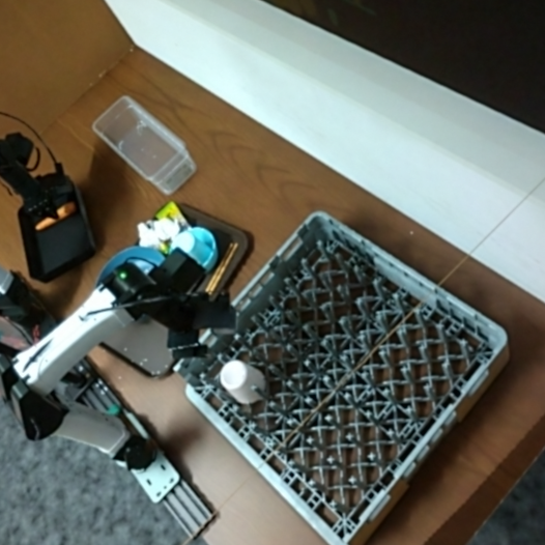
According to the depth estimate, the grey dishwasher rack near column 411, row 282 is 1.27 meters from the camera.
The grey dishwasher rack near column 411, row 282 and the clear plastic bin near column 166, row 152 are 0.83 meters apart.
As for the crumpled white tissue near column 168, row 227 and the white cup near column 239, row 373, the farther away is the crumpled white tissue.
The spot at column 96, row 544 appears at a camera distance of 2.14 meters.
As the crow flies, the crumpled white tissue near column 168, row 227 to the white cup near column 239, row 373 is 0.48 meters.
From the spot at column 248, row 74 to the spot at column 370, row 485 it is 0.92 meters.
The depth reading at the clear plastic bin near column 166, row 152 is 1.74 meters.
